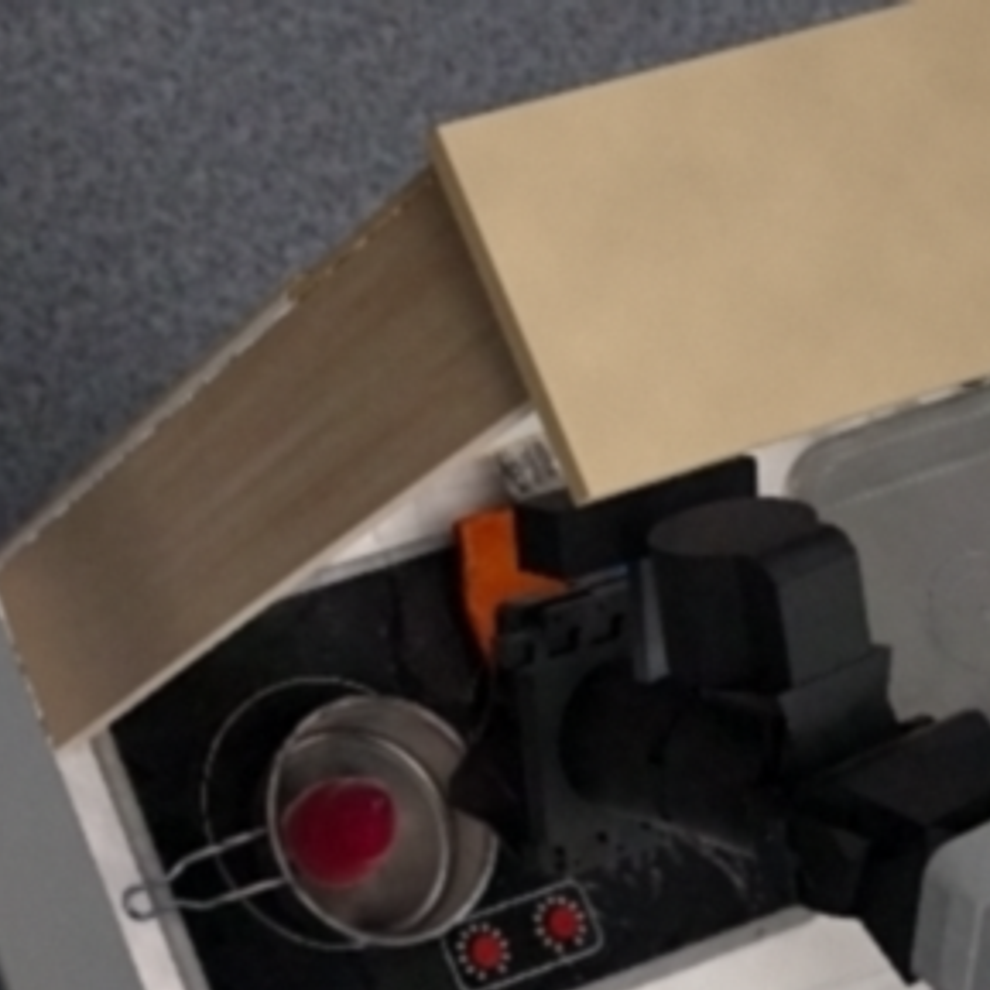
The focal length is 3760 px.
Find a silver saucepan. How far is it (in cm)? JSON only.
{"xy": [416, 745], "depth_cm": 146.6}
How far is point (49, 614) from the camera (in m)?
1.40
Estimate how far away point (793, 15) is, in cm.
245.6
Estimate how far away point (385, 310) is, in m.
1.13
